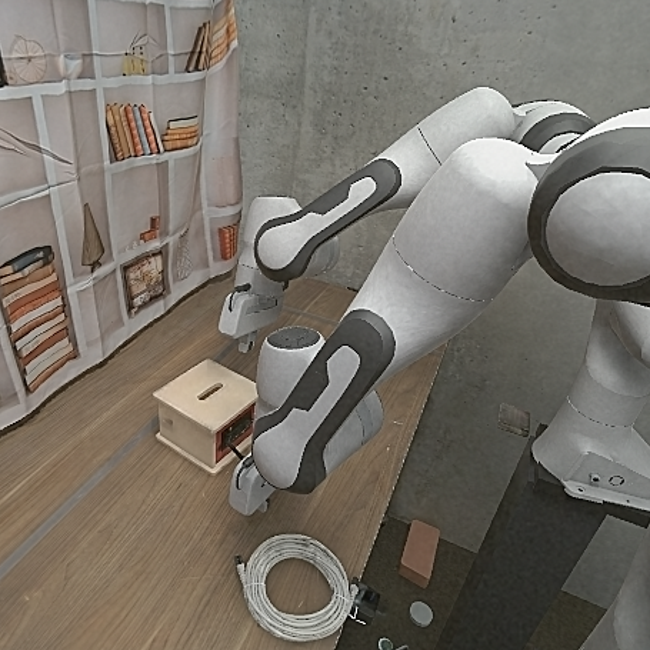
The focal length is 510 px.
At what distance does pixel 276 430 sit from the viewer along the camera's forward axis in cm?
54.6

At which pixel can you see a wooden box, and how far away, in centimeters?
(192, 405), 88.3 centimeters

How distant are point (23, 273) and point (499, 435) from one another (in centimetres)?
138.9

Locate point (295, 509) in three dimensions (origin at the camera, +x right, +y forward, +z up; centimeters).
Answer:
(-5.3, 86.0, -31.2)

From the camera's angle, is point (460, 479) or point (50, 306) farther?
point (460, 479)

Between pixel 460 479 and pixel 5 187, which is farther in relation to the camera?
pixel 460 479

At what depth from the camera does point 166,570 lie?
73.1 centimetres

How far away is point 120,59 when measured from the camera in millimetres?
937

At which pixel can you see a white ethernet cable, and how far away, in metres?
[286, 625], 0.676 metres

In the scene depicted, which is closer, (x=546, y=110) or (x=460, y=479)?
(x=546, y=110)

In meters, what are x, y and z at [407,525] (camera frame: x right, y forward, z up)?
(0.302, 1.931, -0.746)

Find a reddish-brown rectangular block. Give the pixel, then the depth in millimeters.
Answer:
(417, 569), 1710 millimeters

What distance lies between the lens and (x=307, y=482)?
0.549m

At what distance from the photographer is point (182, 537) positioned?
2.562ft

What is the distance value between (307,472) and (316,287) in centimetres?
107.7

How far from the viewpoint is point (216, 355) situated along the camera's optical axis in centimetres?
121.1

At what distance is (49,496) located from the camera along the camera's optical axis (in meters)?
0.807

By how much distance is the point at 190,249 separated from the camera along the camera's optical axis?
1384mm

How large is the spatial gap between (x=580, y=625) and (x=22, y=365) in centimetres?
181.6

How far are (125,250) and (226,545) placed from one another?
2.217 ft
